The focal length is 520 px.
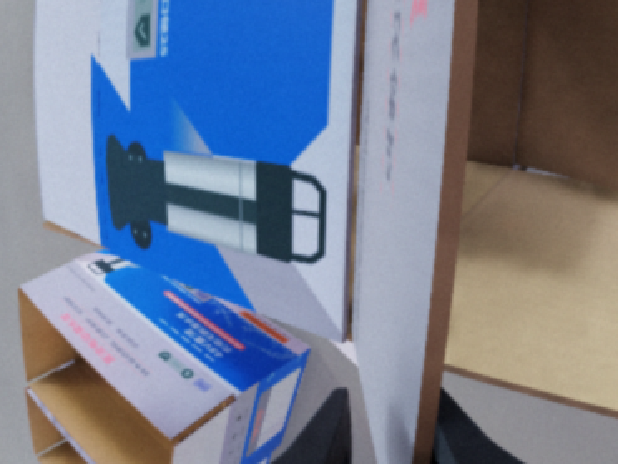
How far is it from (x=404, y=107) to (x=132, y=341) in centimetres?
67.9

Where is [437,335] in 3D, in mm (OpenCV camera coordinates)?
(21, 17, 81)

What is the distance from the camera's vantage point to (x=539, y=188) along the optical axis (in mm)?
320

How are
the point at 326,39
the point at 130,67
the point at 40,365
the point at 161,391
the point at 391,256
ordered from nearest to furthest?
the point at 391,256 → the point at 326,39 → the point at 130,67 → the point at 161,391 → the point at 40,365

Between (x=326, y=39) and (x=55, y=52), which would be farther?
(x=55, y=52)

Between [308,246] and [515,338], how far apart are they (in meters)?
0.089

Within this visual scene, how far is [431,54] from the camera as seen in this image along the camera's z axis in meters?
0.080

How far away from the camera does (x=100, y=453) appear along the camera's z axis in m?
0.749

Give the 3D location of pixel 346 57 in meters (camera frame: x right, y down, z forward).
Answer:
(0.012, -0.061, 0.174)

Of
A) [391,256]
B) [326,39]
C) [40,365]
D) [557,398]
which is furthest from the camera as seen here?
[40,365]

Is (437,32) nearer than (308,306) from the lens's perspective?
Yes

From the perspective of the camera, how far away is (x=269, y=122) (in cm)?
20.2

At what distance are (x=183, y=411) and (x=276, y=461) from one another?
0.589m

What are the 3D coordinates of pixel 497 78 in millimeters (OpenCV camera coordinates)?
(136, -114, 353)

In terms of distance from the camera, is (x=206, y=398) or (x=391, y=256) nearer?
(x=391, y=256)

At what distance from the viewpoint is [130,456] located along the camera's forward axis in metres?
0.763

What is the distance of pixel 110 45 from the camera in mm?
261

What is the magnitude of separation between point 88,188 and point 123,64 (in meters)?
0.088

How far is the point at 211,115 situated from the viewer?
221 mm

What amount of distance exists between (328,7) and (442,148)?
0.122 metres

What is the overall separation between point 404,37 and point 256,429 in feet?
2.450

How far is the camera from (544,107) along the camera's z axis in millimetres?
330

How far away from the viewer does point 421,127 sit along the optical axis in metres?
0.087
